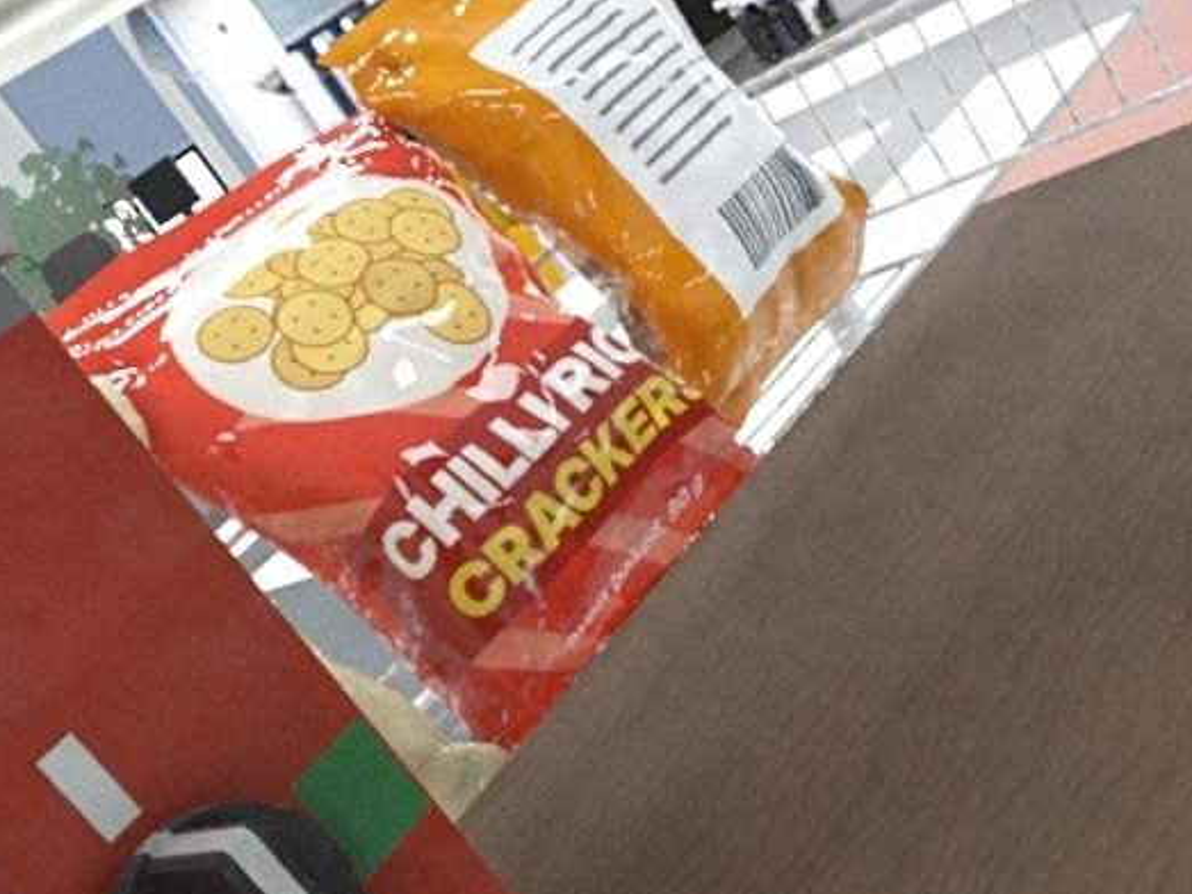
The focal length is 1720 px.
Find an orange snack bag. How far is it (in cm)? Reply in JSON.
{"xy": [516, 19], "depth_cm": 65.6}
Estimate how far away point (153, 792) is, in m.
0.230
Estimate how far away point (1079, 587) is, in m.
0.399
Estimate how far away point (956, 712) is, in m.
0.383
